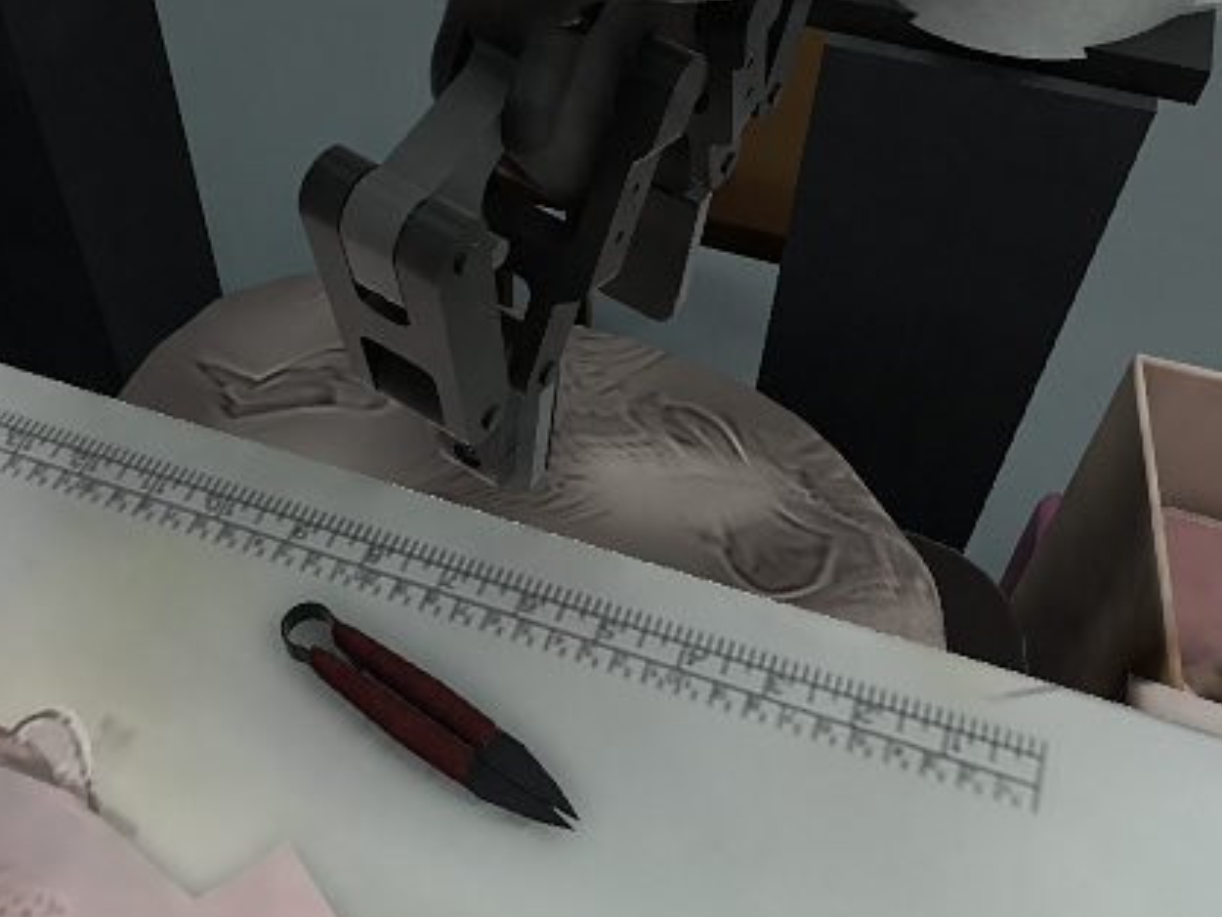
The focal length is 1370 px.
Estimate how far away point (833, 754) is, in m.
0.383
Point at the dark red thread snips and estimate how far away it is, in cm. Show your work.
Location: (441, 733)
Edge pixels: (284, 618), (575, 819)
Size in the image = sqrt((575 - 284)**2 + (819 - 618)**2) = 354 px
Physical size ~ 10.5 cm
Distance = focal length * physical size / size in the image = 1370 * 10.5 / 354 = 40.6 cm
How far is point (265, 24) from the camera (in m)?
1.927
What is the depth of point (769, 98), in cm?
28.2
